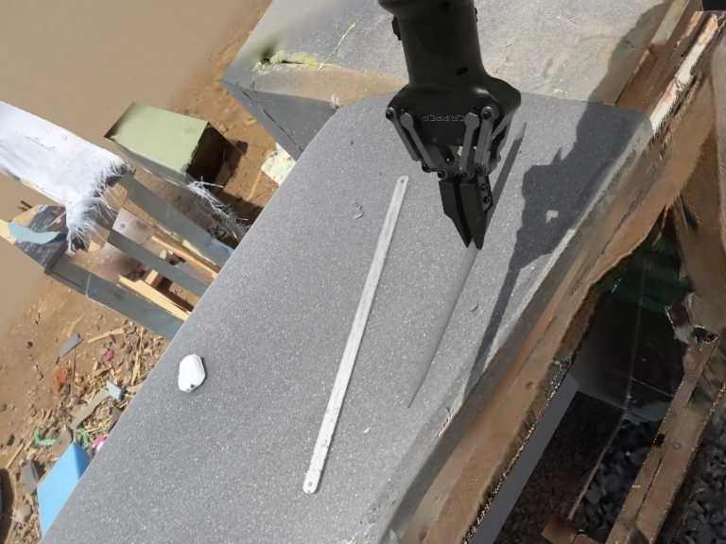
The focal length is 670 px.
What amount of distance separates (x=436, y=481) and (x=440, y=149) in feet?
0.899

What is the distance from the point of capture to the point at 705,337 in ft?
3.154

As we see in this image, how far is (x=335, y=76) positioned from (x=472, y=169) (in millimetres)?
386

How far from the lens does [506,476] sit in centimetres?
60.8

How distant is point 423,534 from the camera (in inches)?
21.31

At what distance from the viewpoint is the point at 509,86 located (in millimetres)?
430

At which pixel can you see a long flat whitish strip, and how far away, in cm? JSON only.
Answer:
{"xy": [355, 335], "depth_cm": 58.0}

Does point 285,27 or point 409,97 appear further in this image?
point 285,27

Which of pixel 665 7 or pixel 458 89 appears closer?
pixel 458 89

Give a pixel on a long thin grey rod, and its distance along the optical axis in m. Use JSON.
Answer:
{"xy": [453, 297], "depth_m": 0.491}

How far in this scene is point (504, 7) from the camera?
696 millimetres

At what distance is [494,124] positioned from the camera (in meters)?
0.426

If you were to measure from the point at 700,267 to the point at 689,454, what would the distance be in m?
0.370

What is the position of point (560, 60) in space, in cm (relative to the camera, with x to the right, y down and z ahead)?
(18.3, -19.6, 61.8)

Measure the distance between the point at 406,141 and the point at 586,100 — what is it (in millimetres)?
205

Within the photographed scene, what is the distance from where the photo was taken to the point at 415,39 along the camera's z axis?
0.415 metres

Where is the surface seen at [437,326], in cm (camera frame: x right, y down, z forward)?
(5.4, 4.0, 48.6)

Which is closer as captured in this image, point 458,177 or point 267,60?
point 458,177

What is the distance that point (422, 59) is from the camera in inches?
16.54
